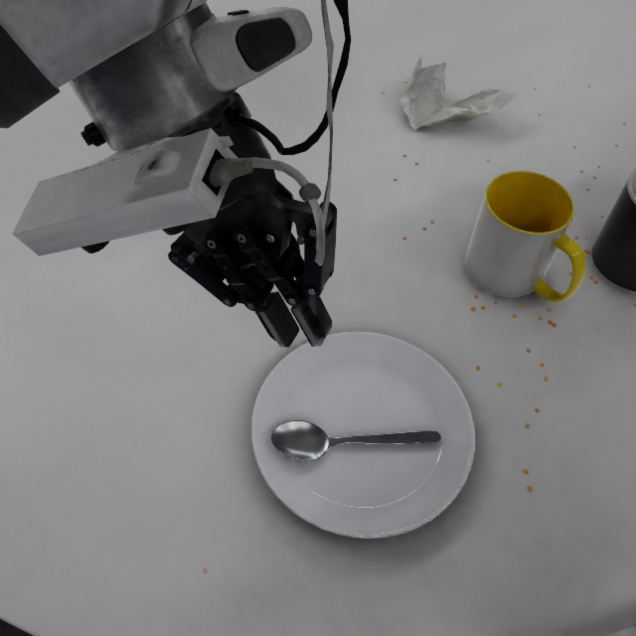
Nearer to camera: the spot at (x=221, y=107), or the silver spoon at (x=303, y=446)? Reply in plain English. Should be the spot at (x=221, y=107).
Depth estimate for the white mug at (x=529, y=233), please. Reply in plain English. Roughly 57.8 centimetres.
Estimate how far the white mug at (x=529, y=233) lies from the white plate at (x=382, y=381) in the physical scene. Reply in plain English. That's roughly 18.6 centimetres.
